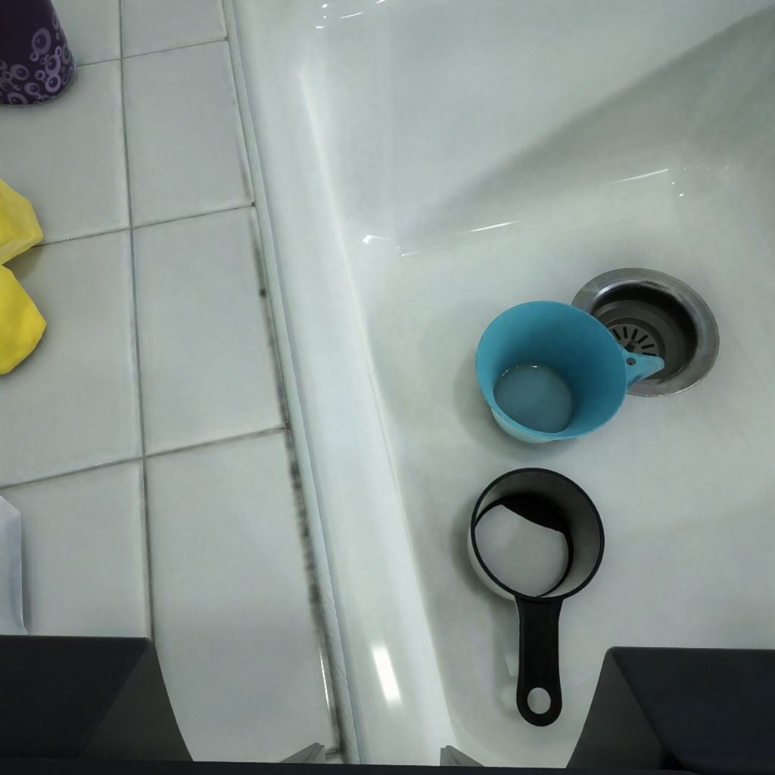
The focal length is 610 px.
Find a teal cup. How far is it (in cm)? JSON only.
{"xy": [568, 375], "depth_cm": 44.2}
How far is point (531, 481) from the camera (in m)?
0.386
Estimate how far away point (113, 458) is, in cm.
23.3
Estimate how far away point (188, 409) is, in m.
0.239
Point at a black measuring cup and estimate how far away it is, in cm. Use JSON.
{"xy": [552, 506], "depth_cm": 41.2}
